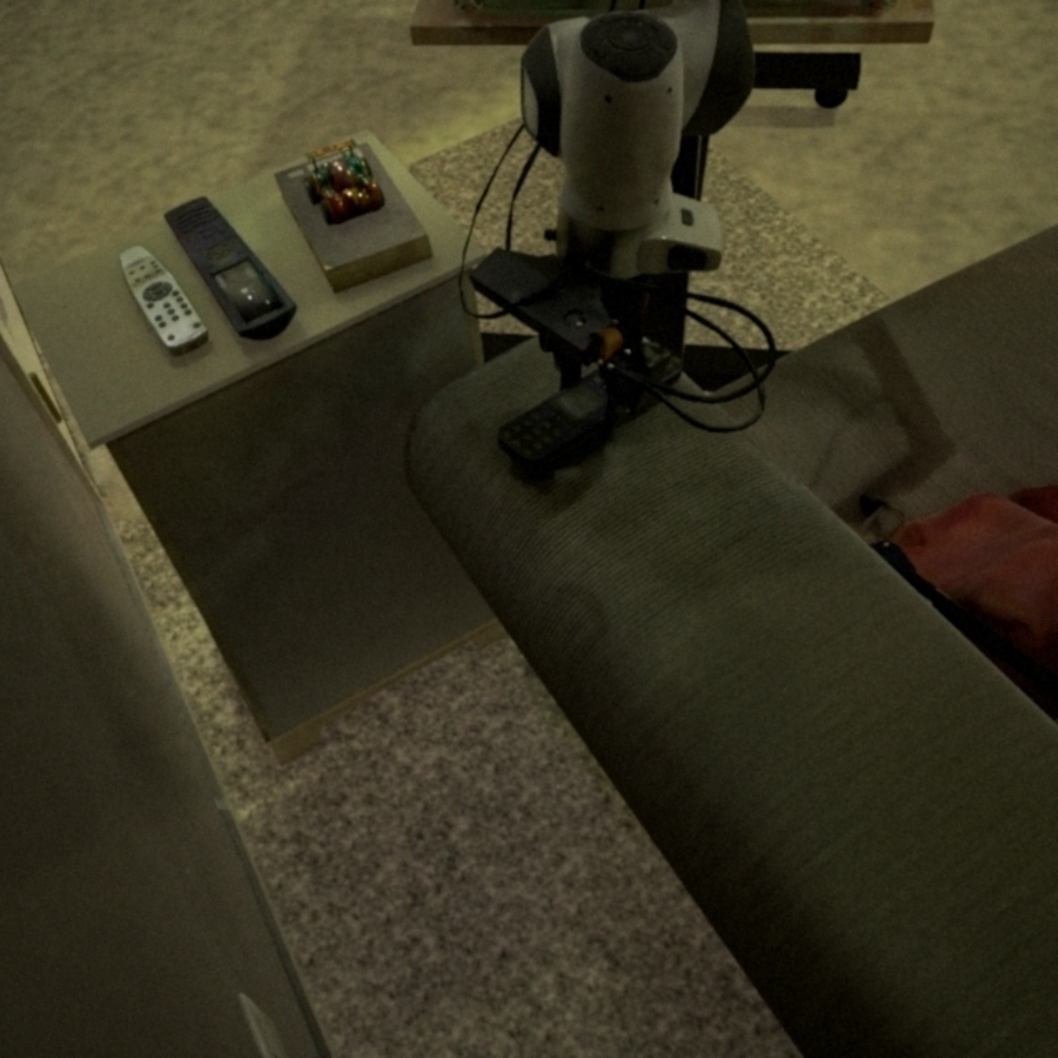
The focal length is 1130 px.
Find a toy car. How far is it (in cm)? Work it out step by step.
Pixel: (335, 194)
Endpoints: (328, 146), (353, 218)
Apparent size = √((353 − 328)² + (218 − 146)²) = 76 px
Actual size ≈ 7.8 cm
Distance from the camera = focal length × actual size ÷ apparent size = 1130 × 7.8 ÷ 76 = 116.0 cm
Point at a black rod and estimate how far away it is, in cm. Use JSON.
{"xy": [1011, 659], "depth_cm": 97.8}
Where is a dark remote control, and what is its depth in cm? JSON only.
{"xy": [569, 409], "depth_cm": 103.3}
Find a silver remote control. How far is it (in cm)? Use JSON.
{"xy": [148, 277], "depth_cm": 112.0}
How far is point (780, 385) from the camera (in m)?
1.443
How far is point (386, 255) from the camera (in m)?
1.090
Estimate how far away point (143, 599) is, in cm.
179.8
